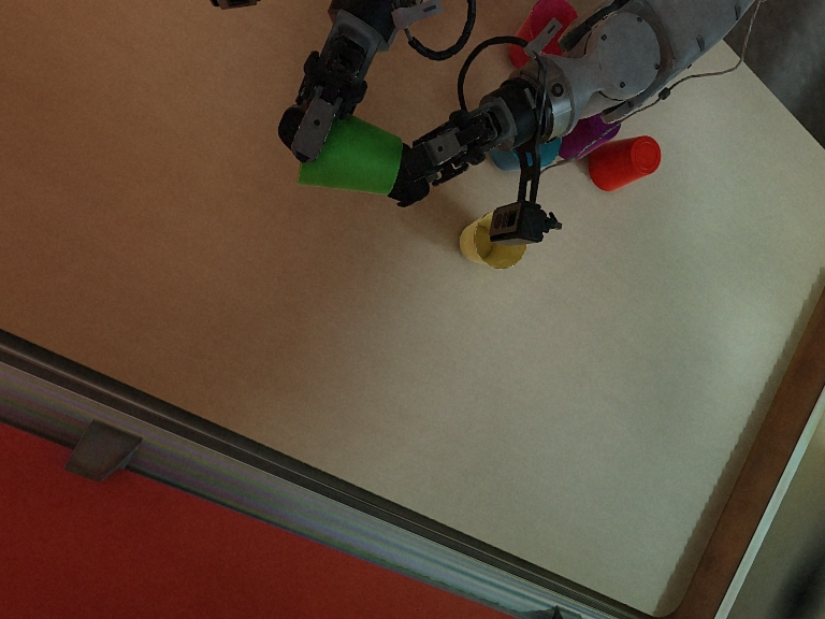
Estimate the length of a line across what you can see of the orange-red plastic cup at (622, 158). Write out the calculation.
True size ~ 6.4 cm
Edges: (615, 141), (633, 181)
Apparent size = sqrt((633 - 615)**2 + (181 - 141)**2) = 44 px
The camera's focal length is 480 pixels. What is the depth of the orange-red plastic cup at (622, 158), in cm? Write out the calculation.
Distance = focal length * true size / apparent size = 480 * 6.4 / 44 = 69.8 cm
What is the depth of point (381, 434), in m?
0.665
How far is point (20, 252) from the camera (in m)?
0.520
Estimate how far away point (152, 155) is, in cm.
55.1
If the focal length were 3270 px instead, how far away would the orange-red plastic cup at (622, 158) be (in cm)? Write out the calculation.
Distance = focal length * true size / apparent size = 3270 * 6.4 / 44 = 475.6 cm
